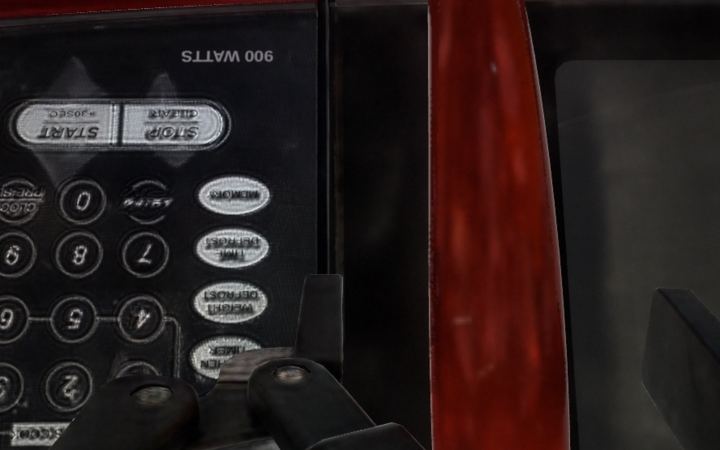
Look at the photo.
the depth at the spot at pixel (328, 405)? -> about 11 cm
If you stretched a string from the spot at pixel (61, 266) straight to the spot at pixel (195, 192), how long would it be? -> about 4 cm
What is the range offset of the spot at pixel (113, 94) behind the spot at pixel (452, 439)? -> about 6 cm
Determine whether the spot at pixel (195, 192) is located at a distance greater than 9 cm from the camera. (yes/no) -> yes
Give me the range from the camera to the spot at pixel (259, 207). -> about 20 cm
